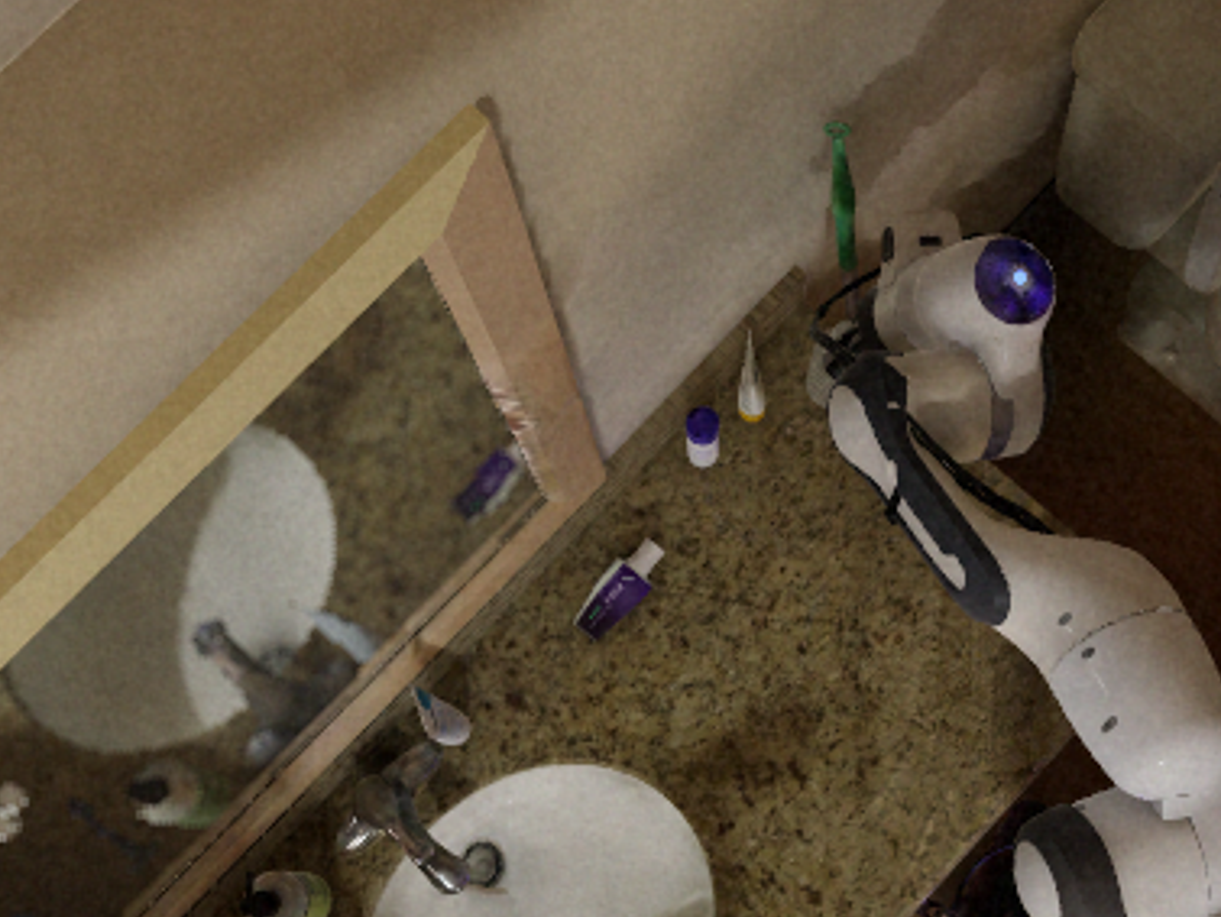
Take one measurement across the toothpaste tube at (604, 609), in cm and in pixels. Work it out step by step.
True span ≈ 8.9 cm
Endpoints: (586, 631), (637, 570)
Apparent span = sqrt((637 - 586)^2 + (631 - 570)^2) = 80 px
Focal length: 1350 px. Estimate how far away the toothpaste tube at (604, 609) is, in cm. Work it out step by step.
Distance = focal length * true span / apparent span = 1350 * 8.9 / 80 = 150.2 cm
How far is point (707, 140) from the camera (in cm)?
104.8
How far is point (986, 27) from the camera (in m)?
1.412
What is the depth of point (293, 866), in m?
1.468
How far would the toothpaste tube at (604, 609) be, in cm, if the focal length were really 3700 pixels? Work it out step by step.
Distance = focal length * true span / apparent span = 3700 * 8.9 / 80 = 411.6 cm
